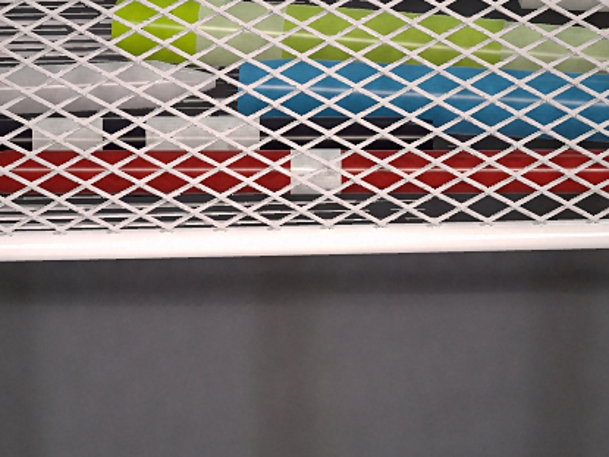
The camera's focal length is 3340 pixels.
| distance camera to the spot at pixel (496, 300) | 68 cm |
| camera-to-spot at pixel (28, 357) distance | 68 cm |
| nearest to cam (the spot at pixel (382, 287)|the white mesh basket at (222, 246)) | the white mesh basket at (222, 246) |
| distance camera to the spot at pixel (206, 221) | 52 cm |
